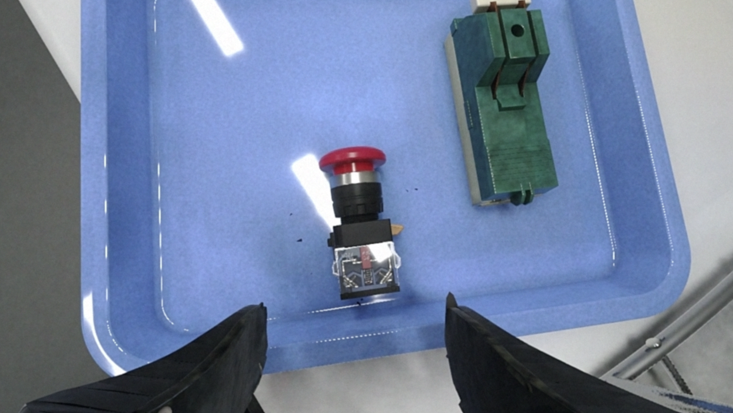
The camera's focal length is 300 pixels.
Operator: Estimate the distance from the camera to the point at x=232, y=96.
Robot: 7.6in
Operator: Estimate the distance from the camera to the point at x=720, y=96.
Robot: 8.8in
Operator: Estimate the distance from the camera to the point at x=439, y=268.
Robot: 7.4in
